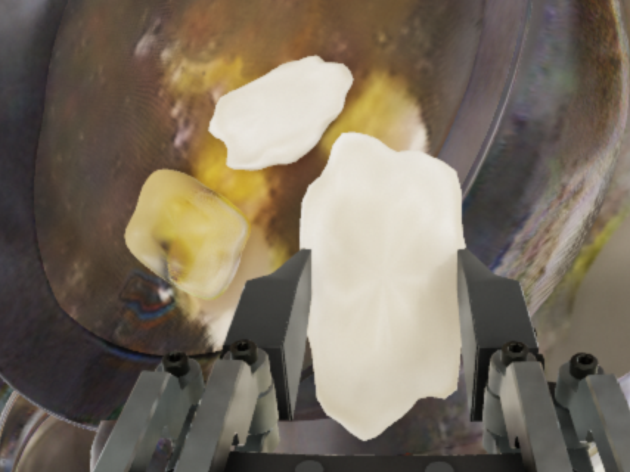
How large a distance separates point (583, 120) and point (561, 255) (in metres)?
0.074

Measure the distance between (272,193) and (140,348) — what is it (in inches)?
3.96

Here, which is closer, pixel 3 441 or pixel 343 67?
pixel 343 67

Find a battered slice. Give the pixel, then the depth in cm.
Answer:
(412, 211), 17.8 cm

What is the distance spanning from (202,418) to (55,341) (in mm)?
271

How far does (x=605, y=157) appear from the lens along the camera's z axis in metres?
0.317

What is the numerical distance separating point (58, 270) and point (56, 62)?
14.3 centimetres

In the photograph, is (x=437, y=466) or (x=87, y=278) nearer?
(x=437, y=466)

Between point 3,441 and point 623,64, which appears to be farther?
point 3,441

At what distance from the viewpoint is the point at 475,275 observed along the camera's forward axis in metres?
0.158

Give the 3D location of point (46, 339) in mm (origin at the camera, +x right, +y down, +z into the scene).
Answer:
(-145, 57, 348)

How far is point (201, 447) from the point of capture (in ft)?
0.325

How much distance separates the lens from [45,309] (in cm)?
36.4

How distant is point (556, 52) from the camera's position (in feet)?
0.896

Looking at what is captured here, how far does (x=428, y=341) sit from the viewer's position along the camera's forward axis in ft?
0.585

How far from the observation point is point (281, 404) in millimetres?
143

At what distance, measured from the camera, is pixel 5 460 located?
18.09 inches

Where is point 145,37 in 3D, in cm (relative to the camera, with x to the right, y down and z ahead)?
(-10.0, -11.2, 37.5)
